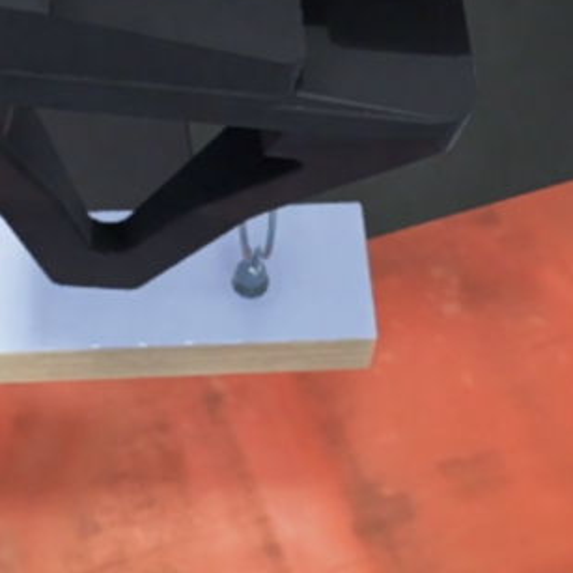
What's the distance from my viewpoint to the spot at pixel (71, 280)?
20.6 centimetres
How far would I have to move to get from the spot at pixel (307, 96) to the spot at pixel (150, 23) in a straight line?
1.9 centimetres
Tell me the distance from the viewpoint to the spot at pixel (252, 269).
27.8 centimetres
